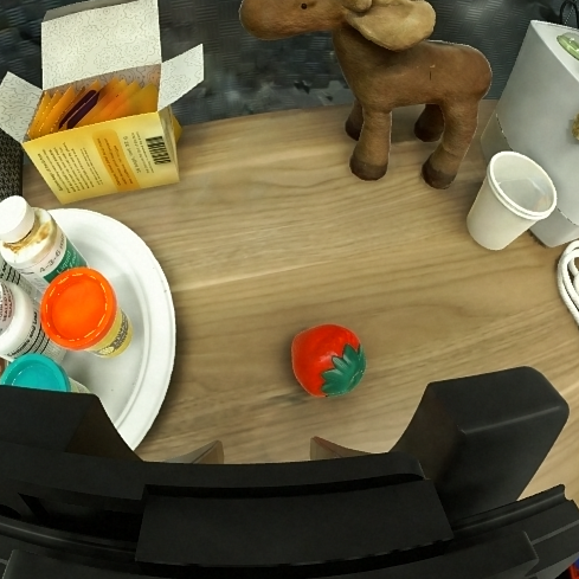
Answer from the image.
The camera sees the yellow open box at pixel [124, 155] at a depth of 26 centimeters.
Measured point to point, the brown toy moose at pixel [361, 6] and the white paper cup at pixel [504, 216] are 18 centimeters apart.
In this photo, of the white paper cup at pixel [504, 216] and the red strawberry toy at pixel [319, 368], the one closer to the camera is the red strawberry toy.
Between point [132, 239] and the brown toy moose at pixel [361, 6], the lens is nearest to the brown toy moose at pixel [361, 6].
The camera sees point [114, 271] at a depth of 27 centimeters.
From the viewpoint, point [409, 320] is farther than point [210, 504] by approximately 24 centimeters.
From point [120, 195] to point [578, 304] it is 41 centimeters.
